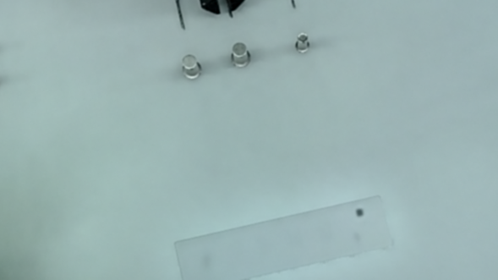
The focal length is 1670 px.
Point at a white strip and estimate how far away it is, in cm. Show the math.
Pixel: (353, 233)
Opposite edges: (180, 267), (386, 220)
Size in pixels = √((386 - 180)² + (267 - 220)²) = 211 px
Actual size ≈ 29.0 cm
Depth = focal length · actual size / size in pixels = 1670 · 29.0 / 211 = 229.5 cm
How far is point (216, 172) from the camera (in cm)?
233.7
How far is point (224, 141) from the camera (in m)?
2.346
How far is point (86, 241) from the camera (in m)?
2.335
